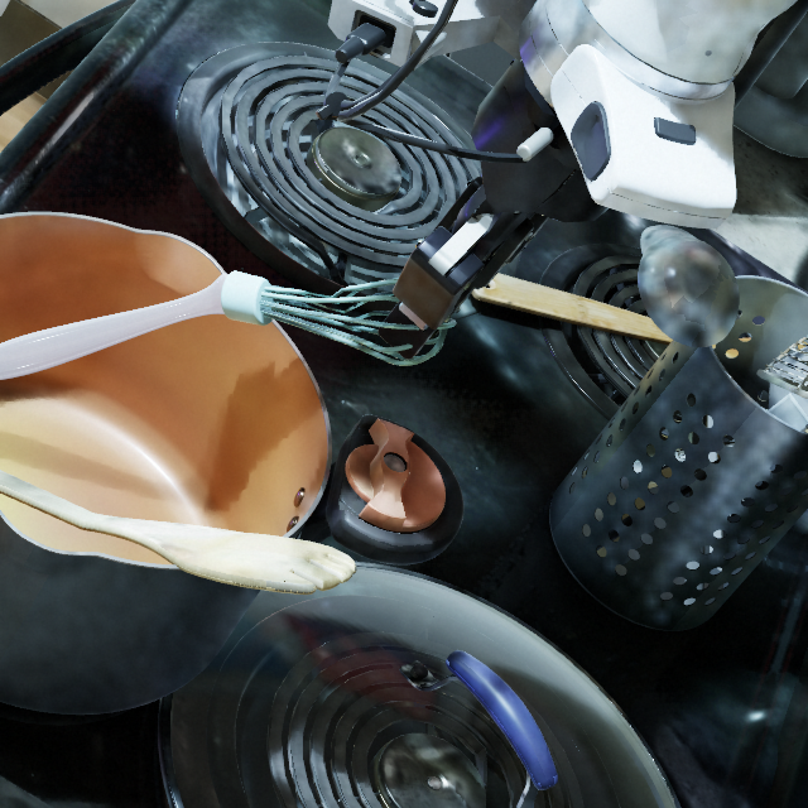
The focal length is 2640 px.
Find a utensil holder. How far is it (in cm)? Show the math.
Location: (729, 395)
Edges: (632, 392), (796, 521)
Size in pixels = sqrt((796 - 632)^2 + (521 - 392)^2) = 209 px
Actual size ≈ 11.8 cm
Distance from the camera = focal length * actual size / size in pixels = 2640 * 11.8 / 209 = 149.1 cm
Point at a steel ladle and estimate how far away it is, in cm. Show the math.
Location: (684, 277)
Edges: (647, 248), (729, 331)
Size in pixels = sqrt((729 - 647)^2 + (331 - 248)^2) = 117 px
Actual size ≈ 6.3 cm
Distance from the camera = focal length * actual size / size in pixels = 2640 * 6.3 / 117 = 142.2 cm
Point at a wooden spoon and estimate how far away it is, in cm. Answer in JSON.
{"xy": [519, 294], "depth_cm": 166.4}
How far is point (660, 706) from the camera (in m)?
1.502
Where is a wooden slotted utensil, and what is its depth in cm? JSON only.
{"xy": [188, 543], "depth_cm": 121.1}
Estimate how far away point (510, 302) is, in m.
1.656
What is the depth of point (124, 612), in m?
1.216
